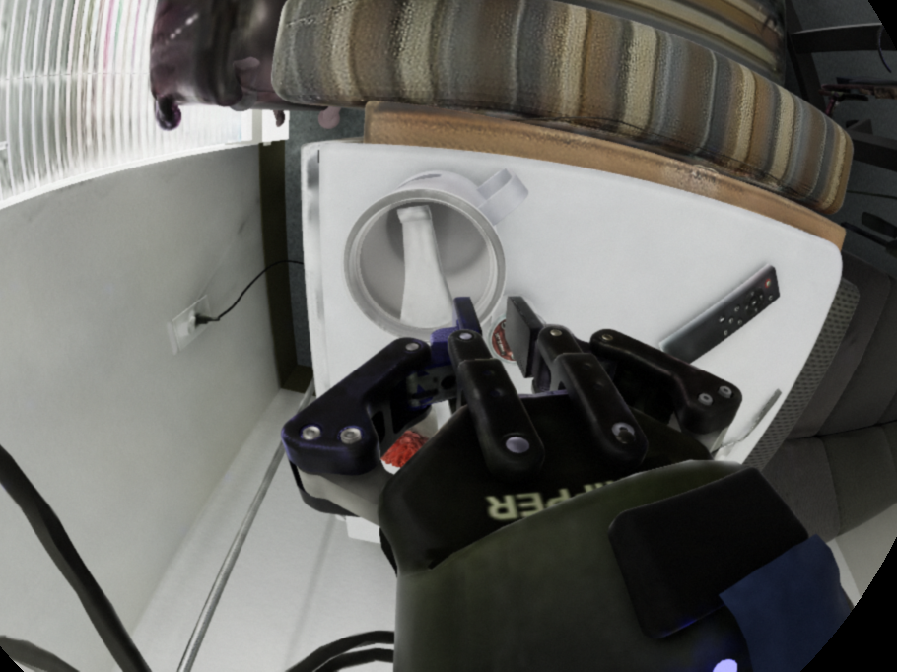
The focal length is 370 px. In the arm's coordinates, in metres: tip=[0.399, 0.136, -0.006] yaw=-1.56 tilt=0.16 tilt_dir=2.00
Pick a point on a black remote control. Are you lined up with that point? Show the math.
Black remote control: at (697, 329)
Spot straight below the gripper: (484, 278)
Gap right in the image ≈ 0.217 m
Gap up in the image ≈ -0.075 m
Image right, in the arm's axes = (cos(yaw), sin(yaw)) = (cos(-1.56), sin(-1.56)) = (0.011, -1.000)
Image up, in the arm's axes = (-sin(yaw), cos(yaw)) = (1.000, 0.011)
Move = gap right * image right + gap up * image up = 0.217 * (0.011, -1.000) + (-0.075) * (1.000, 0.011) = (-0.073, -0.218) m
New position = tip + move = (0.399, 0.136) + (-0.073, -0.218) = (0.326, -0.082) m
Length of the move = sqrt((-0.073)^2 + (-0.218)^2) = 0.230 m
Lined up (within 0.02 m)? 0.230 >= 0.02, so no
